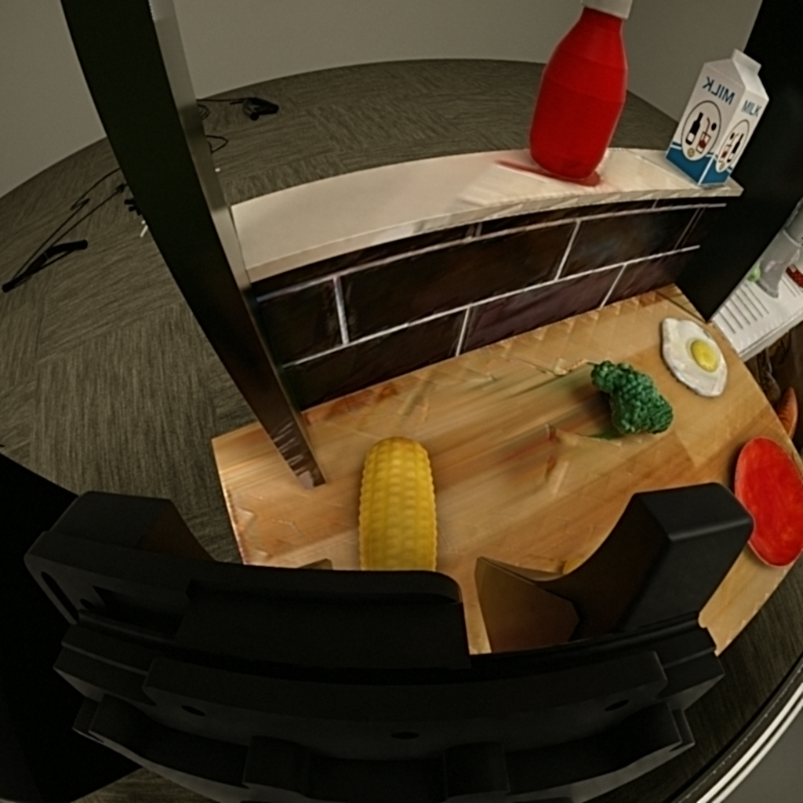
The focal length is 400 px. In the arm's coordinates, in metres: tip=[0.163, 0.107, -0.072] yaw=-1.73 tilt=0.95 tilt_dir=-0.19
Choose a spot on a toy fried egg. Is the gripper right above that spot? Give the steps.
Toy fried egg: at (707, 368)
Spot straight below the gripper: (403, 569)
Error right in the picture ≈ 0.233 m
Error up in the picture ≈ 0.120 m
Picture right, in the arm's axes = (cos(yaw), sin(yaw)) = (cos(-1.73), sin(-1.73)) = (-0.159, -0.987)
Picture up, in the arm's axes = (-sin(yaw), cos(yaw)) = (0.987, -0.159)
Move = error right * picture right + error up * picture up = 0.233 * (-0.159, -0.987) + 0.120 * (0.987, -0.159) = (0.081, -0.249) m
Goal = tip + move = (0.163, 0.107) + (0.081, -0.249) = (0.244, -0.142) m
Length of the move = sqrt(0.081^2 + (-0.249)^2) = 0.262 m
Lined up (within 0.02 m)? 0.262 >= 0.02, so no
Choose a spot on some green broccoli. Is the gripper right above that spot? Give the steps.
Green broccoli: at (633, 412)
Spot straight below the gripper: (403, 569)
Error right in the picture ≈ 0.130 m
Error up in the picture ≈ 0.074 m
Picture right, in the arm's axes = (cos(yaw), sin(yaw)) = (cos(-1.73), sin(-1.73)) = (-0.159, -0.987)
Picture up, in the arm's axes = (-sin(yaw), cos(yaw)) = (0.987, -0.159)
Move = error right * picture right + error up * picture up = 0.130 * (-0.159, -0.987) + 0.074 * (0.987, -0.159) = (0.052, -0.140) m
Goal = tip + move = (0.163, 0.107) + (0.052, -0.140) = (0.215, -0.033) m
Length of the move = sqrt(0.052^2 + (-0.140)^2) = 0.149 m
Lined up (within 0.02 m)? 0.149 >= 0.02, so no
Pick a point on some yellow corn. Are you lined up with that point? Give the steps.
Yellow corn: at (408, 542)
Spot straight below the gripper: (403, 569)
Error right in the picture ≈ 0.002 m
Error up in the picture ≈ 0.011 m
Picture right, in the arm's axes = (cos(yaw), sin(yaw)) = (cos(-1.73), sin(-1.73)) = (-0.159, -0.987)
Picture up, in the arm's axes = (-sin(yaw), cos(yaw)) = (0.987, -0.159)
Move = error right * picture right + error up * picture up = 0.002 * (-0.159, -0.987) + 0.011 * (0.987, -0.159) = (0.011, -0.004) m
Goal = tip + move = (0.163, 0.107) + (0.011, -0.004) = (0.174, 0.103) m
Length of the move = sqrt(0.011^2 + (-0.004)^2) = 0.012 m
Lined up (within 0.02 m)? 0.012 < 0.02, so yes
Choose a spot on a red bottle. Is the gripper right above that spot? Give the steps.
Red bottle: at (590, 110)
Spot straight below the gripper: (403, 569)
Error right in the picture ≈ 0.075 m
Error up in the picture ≈ 0.148 m
Picture right, in the arm's axes = (cos(yaw), sin(yaw)) = (cos(-1.73), sin(-1.73)) = (-0.159, -0.987)
Picture up, in the arm's axes = (-sin(yaw), cos(yaw)) = (0.987, -0.159)
Move = error right * picture right + error up * picture up = 0.075 * (-0.159, -0.987) + 0.148 * (0.987, -0.159) = (0.134, -0.098) m
Goal = tip + move = (0.163, 0.107) + (0.134, -0.098) = (0.297, 0.009) m
Length of the move = sqrt(0.134^2 + (-0.098)^2) = 0.166 m
Lined up (within 0.02 m)? 0.166 >= 0.02, so no
